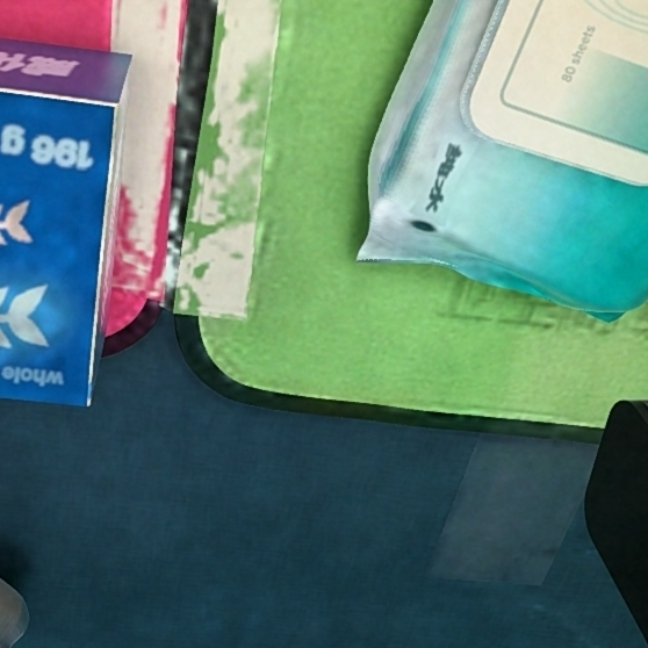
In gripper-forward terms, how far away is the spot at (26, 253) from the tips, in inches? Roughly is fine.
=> 5 in
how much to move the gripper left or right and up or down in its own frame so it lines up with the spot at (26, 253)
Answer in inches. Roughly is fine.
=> left 2 in / down 1 in
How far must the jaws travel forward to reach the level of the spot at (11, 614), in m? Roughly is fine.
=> 0.14 m
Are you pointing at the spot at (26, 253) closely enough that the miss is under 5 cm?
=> no
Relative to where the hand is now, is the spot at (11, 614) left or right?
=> left
